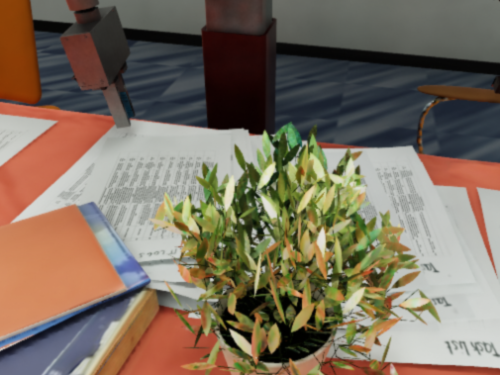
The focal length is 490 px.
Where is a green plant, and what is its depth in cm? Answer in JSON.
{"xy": [259, 330], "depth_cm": 31.8}
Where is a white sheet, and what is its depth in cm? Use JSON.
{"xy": [76, 175], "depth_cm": 76.4}
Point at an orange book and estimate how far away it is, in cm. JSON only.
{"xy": [40, 253], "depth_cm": 55.6}
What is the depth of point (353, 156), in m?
0.466
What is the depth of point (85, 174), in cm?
76.8
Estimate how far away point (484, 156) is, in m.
2.302
